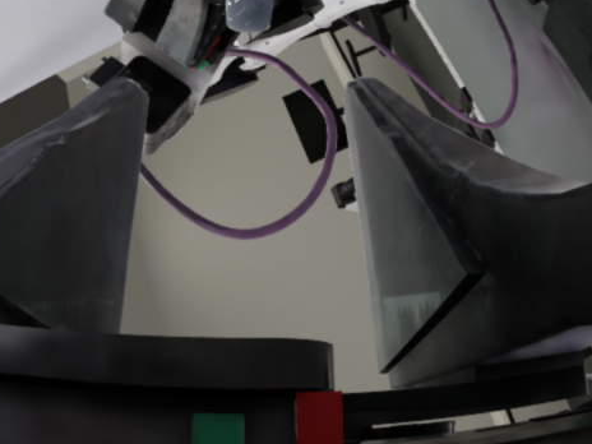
Input: Is the surface at (286,70) further back in the scene than the surface at (38,17)? Yes or no?
Output: no
Input: I'd like to know the distance between the surface at (95,250) and the surface at (38,17).
Output: 85.0cm
Input: How far does the surface at (399,392) lie from the point of view of this shot?
Output: 8.2cm
Input: Need to know if the surface at (95,250) is further from the camera than the surface at (574,14). Yes or no?
Output: no
Input: Quick one: depth of the surface at (359,412)?
Output: 8.0cm
Input: The surface at (590,142) is how far from the camera?
Output: 60.9cm
